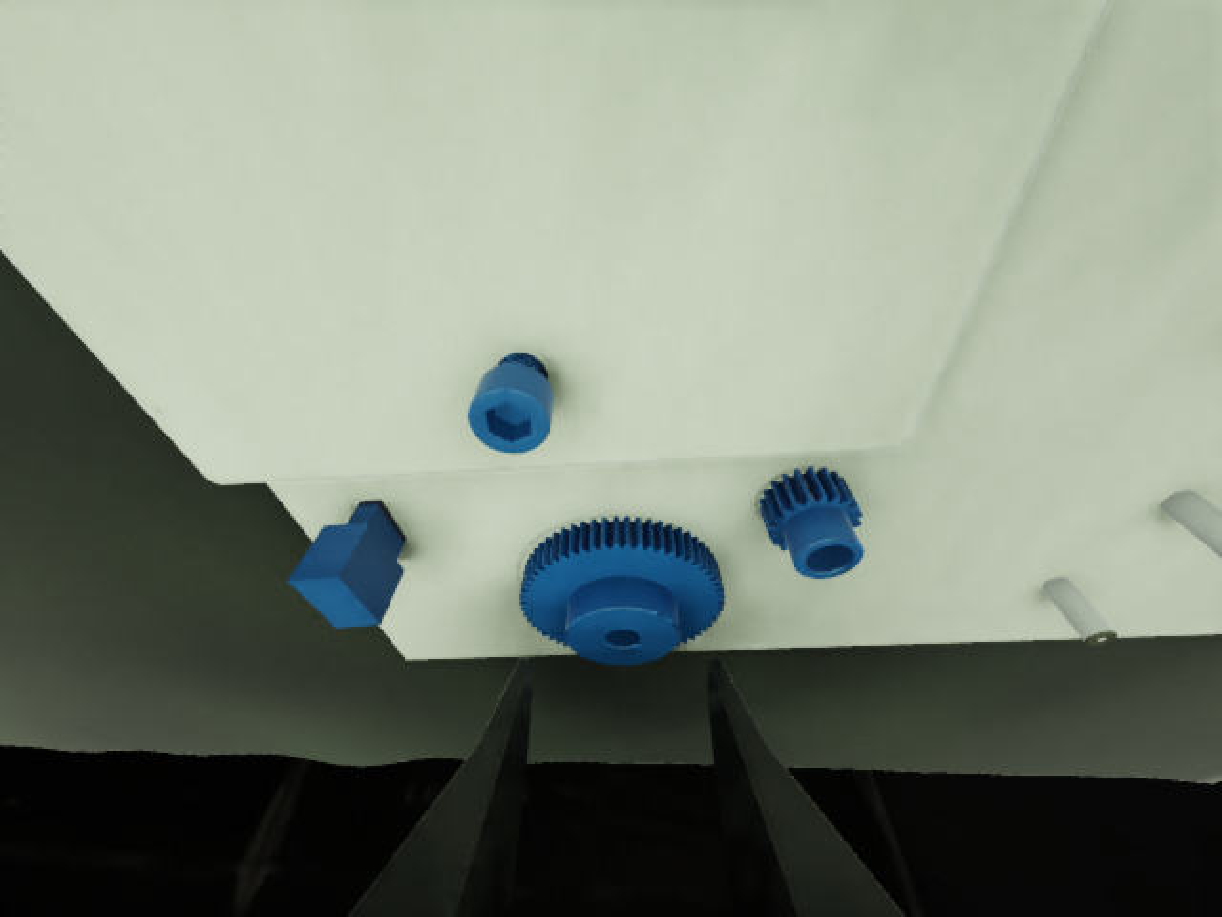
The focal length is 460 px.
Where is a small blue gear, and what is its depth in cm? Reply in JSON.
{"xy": [814, 528], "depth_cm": 10.6}
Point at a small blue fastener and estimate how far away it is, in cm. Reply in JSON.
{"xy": [526, 419], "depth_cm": 7.7}
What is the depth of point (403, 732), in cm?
25.2
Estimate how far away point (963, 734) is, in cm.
25.4
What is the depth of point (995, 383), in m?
0.099
